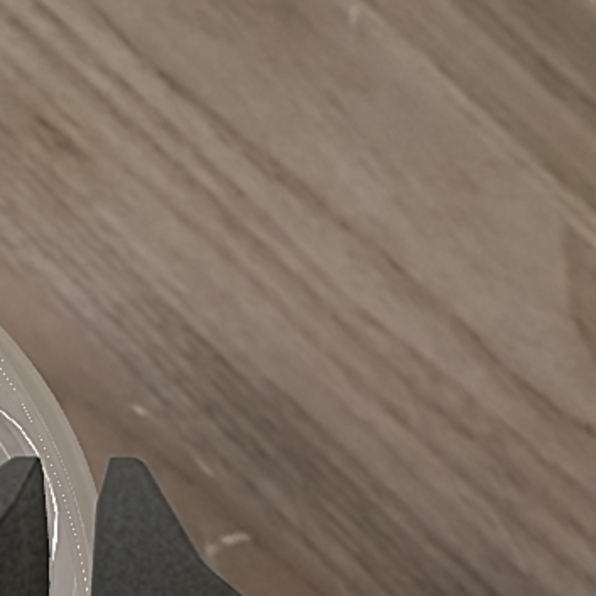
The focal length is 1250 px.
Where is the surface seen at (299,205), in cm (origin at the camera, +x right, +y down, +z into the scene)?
(0.0, -1.7, 24.3)

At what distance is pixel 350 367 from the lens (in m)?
0.238

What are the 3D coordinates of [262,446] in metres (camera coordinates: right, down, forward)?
(-0.007, 0.028, 0.234)

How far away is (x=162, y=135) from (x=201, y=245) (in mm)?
22

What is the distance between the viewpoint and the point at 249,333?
23.7cm

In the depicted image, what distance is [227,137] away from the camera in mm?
244

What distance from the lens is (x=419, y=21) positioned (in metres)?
0.252

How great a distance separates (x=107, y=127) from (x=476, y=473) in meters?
0.096

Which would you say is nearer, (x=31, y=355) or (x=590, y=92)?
(x=31, y=355)

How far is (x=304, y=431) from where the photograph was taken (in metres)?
0.235

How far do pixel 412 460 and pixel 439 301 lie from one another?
3.1 centimetres

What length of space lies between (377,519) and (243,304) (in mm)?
48

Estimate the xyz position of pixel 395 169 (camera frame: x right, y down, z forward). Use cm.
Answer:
(1.8, -2.4, 24.6)

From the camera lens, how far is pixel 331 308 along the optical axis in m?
0.240

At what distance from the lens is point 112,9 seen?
0.807 ft

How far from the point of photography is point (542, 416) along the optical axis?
0.789 feet

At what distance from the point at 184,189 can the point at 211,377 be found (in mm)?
36

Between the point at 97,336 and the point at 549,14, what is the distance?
0.108 metres

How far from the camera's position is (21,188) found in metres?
0.238
